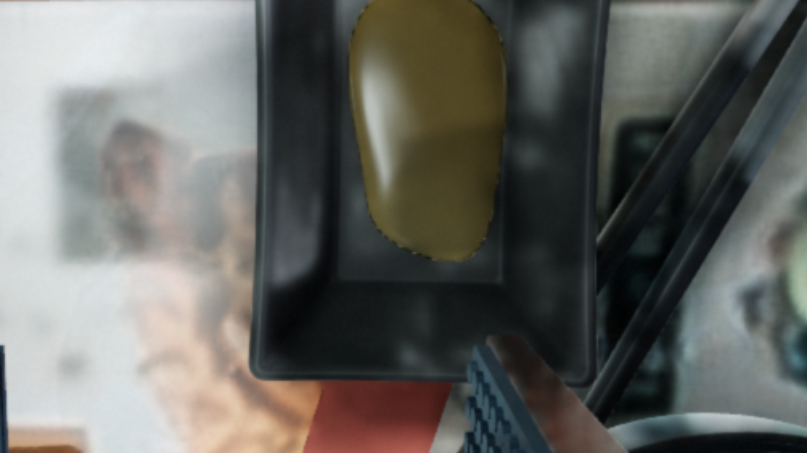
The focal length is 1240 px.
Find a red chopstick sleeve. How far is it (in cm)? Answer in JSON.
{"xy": [380, 434], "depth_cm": 27.2}
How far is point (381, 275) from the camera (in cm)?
25.6
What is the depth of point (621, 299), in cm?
26.5
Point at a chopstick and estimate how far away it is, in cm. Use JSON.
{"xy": [659, 174], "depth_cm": 25.3}
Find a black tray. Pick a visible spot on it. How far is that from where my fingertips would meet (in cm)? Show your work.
Where the fingertips would meet: pixel (235, 405), depth ~ 17.8 cm
Black tray: pixel (378, 68), depth ~ 24.6 cm
Ahead = object depth - fingertip depth = 24.6 - 17.8 = 6.8 cm
Right of the fingertips ~ 2.8 cm
Down from the fingertips ~ -5.5 cm
Distance = sqrt(ahead**2 + right**2 + down**2) = sqrt(6.8**2 + 2.8**2 + (-5.5)**2) = 9.2 cm
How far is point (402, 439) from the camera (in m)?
0.27
